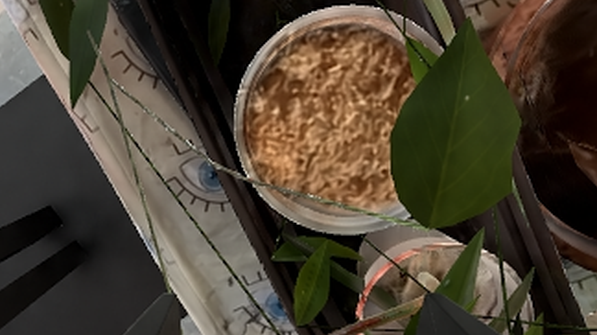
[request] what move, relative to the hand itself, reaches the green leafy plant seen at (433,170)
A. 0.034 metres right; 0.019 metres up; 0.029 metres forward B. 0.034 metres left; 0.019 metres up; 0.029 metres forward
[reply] A.
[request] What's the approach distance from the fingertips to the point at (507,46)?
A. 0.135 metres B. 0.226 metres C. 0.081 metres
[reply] B.
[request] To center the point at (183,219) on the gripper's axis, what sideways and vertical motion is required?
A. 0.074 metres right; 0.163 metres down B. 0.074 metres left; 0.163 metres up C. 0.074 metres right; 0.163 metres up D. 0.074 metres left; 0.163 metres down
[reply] D.
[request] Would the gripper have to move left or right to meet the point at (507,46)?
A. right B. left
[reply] A.
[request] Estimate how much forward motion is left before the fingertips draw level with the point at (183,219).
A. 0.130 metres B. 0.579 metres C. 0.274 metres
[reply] C.
